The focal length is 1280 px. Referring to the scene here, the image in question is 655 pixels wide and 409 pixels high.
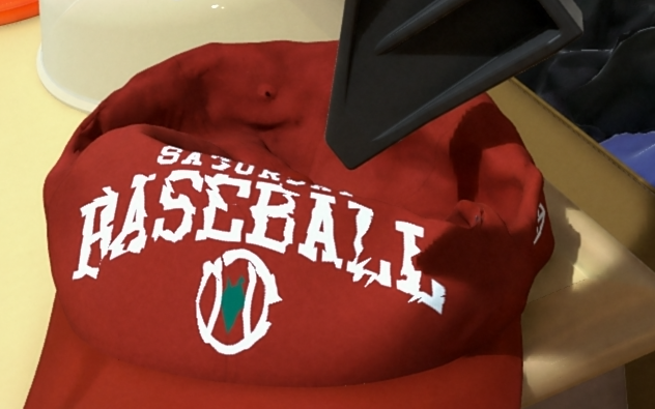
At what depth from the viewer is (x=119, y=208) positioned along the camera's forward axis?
427 millimetres

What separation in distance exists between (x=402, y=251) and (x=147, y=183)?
87mm

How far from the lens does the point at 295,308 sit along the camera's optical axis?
40.0cm

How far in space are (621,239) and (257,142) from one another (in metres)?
0.190

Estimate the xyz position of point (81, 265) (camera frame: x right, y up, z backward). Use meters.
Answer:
(-0.084, -0.021, -0.434)

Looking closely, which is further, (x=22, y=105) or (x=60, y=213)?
(x=22, y=105)

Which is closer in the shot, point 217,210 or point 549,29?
point 549,29

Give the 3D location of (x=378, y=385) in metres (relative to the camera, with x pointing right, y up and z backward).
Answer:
(0.016, -0.057, -0.401)

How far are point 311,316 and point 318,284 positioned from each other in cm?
1.1

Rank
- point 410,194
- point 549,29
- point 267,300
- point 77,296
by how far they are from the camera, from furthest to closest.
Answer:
point 410,194, point 77,296, point 267,300, point 549,29

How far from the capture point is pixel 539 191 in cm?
44.5

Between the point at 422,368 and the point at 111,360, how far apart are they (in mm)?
102

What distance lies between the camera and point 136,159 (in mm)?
428

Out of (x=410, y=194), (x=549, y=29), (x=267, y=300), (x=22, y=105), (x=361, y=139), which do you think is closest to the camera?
(x=549, y=29)

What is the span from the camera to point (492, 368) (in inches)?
16.61

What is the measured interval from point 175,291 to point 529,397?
0.414ft

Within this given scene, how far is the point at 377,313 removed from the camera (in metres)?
0.398

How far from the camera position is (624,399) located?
1.604 feet

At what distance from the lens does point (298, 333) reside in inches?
15.66

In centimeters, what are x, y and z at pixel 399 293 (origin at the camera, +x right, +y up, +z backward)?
(2.2, -2.8, -40.0)

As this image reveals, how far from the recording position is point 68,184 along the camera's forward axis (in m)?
0.444

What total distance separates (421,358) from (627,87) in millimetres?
508

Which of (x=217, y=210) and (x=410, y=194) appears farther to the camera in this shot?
(x=410, y=194)
